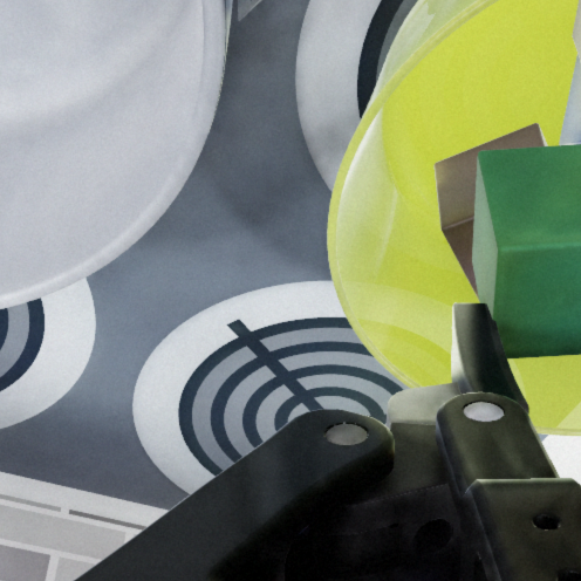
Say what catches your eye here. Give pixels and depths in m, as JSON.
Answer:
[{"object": "green block", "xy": [567, 251], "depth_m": 0.145}]

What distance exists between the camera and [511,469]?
10.9 centimetres

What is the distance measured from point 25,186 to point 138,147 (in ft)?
0.104

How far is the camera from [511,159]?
0.160 meters

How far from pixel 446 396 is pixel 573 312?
0.029m

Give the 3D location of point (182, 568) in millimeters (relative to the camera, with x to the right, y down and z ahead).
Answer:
(-10, 27, 94)

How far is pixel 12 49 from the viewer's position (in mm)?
207

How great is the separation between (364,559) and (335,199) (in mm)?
73

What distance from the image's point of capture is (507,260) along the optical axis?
0.147 metres

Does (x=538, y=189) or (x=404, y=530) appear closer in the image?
(x=404, y=530)

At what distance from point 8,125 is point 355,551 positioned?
133 mm

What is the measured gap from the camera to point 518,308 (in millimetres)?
154

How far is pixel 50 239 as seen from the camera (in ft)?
0.596

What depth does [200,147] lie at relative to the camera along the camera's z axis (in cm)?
15.3

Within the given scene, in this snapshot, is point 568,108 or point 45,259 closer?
point 45,259

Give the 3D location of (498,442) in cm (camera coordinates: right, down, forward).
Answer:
(2.5, 1.8, 11.5)

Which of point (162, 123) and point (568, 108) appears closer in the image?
point (162, 123)

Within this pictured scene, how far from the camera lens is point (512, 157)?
6.33 inches
